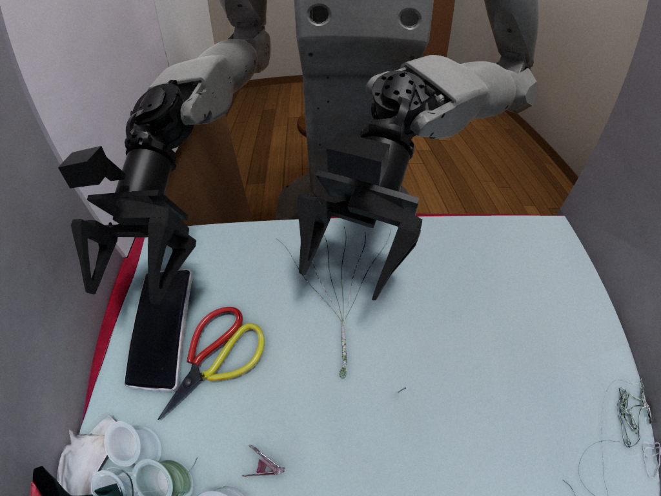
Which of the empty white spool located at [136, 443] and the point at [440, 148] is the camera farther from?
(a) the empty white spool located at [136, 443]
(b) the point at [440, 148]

b

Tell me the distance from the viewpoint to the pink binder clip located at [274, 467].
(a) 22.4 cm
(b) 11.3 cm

a

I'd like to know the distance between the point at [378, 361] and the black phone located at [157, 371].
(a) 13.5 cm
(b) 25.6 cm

b

